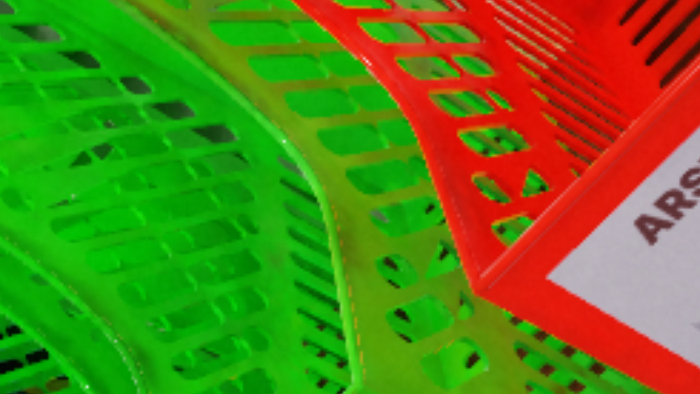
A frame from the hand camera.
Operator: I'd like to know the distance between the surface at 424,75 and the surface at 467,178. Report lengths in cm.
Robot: 14.0
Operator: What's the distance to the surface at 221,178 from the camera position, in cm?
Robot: 48.8
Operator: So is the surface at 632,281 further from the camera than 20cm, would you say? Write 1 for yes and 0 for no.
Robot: 1
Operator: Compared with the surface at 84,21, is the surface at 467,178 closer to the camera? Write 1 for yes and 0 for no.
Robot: 1
